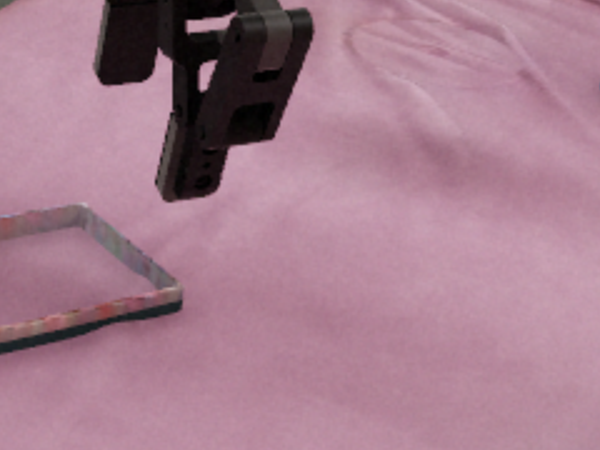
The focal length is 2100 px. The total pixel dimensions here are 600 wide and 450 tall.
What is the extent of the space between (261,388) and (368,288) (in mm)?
98

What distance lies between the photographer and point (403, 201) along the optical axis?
0.909 m

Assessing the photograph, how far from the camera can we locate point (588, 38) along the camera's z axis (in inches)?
44.69

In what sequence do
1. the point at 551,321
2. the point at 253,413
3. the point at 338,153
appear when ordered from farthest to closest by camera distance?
1. the point at 338,153
2. the point at 551,321
3. the point at 253,413

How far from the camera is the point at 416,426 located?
741mm

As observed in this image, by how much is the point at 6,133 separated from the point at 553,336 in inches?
10.10

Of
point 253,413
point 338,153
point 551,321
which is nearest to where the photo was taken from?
point 253,413

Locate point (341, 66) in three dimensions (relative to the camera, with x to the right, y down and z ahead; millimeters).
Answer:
(21, -79, 1042)

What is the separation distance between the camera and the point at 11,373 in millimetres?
729

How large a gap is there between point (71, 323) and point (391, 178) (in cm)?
21.9

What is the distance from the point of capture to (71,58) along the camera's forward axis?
39.27 inches

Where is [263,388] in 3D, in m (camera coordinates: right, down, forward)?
(-0.013, 0.058, 0.747)

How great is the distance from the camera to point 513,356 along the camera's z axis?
798 millimetres

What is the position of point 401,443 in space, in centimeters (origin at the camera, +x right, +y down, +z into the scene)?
(3.5, 7.5, 72.8)

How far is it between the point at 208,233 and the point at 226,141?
16.3cm

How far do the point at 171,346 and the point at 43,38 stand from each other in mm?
295

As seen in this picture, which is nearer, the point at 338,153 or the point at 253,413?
the point at 253,413

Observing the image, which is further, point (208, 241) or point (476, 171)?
point (476, 171)

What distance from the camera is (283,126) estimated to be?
96.3cm

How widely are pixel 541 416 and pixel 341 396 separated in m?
0.073

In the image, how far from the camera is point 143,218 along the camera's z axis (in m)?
0.855

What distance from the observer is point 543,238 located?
896 millimetres
